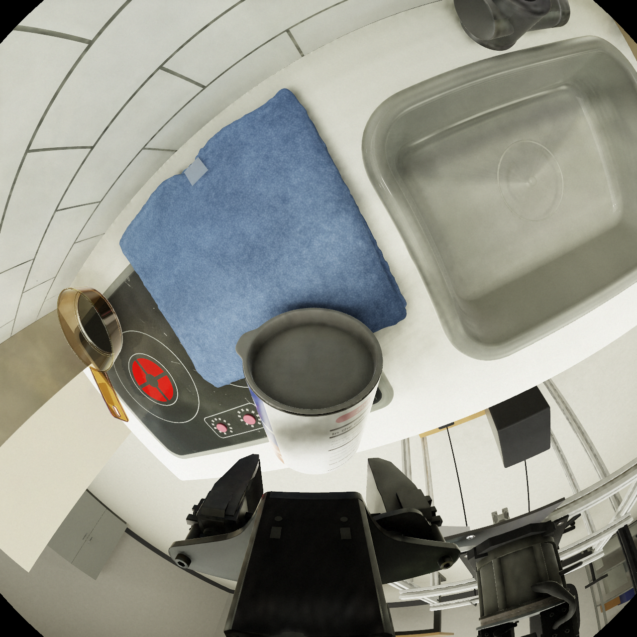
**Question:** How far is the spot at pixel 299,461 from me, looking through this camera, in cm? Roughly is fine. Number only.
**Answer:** 15

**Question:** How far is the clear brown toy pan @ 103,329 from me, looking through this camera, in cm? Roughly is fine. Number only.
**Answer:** 22

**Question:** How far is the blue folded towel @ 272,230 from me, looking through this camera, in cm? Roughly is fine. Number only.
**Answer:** 15

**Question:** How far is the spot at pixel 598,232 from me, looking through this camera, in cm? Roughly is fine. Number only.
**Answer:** 16

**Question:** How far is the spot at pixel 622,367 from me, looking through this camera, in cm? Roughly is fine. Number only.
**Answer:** 80

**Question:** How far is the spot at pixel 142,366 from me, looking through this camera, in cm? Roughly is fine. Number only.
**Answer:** 24

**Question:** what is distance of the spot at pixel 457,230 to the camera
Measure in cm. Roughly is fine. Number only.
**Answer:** 20

